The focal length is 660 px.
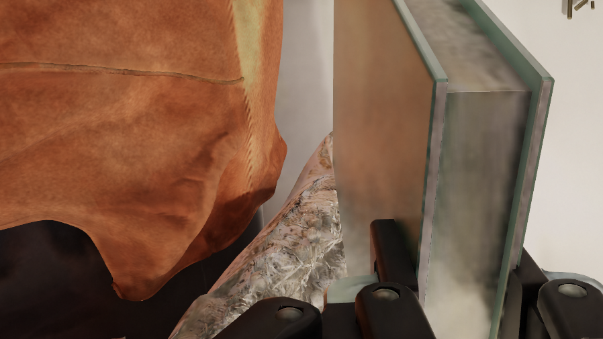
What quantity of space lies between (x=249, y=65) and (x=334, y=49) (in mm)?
83

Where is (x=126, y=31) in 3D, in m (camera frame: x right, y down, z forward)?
(-0.092, -0.073, 0.348)

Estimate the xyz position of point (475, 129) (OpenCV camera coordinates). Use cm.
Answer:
(3.3, -0.8, 12.4)

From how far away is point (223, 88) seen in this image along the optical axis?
1.315 feet

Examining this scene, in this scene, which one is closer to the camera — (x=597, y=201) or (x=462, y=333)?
(x=462, y=333)

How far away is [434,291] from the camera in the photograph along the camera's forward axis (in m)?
0.144

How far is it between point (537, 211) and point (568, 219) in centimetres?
4.8

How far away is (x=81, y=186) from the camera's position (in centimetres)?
36.0

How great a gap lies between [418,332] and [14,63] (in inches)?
10.26

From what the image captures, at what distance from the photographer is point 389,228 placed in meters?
0.158

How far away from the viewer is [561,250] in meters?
1.012

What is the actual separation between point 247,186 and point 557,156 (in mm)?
742

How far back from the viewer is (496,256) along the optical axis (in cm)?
14.0

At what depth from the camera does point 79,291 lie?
0.466m

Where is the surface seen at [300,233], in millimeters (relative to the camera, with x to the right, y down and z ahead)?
(-1, 45, 460)

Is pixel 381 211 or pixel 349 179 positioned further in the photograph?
pixel 349 179

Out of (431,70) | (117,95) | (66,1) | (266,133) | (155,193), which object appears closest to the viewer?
(431,70)

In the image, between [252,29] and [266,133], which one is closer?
[252,29]

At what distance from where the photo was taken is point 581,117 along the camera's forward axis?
1074mm

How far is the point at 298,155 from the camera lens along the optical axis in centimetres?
108.2

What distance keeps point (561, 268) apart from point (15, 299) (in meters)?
0.815

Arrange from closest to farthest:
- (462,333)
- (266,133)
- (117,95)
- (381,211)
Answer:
(462,333) < (381,211) < (117,95) < (266,133)

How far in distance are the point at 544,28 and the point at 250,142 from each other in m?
0.848
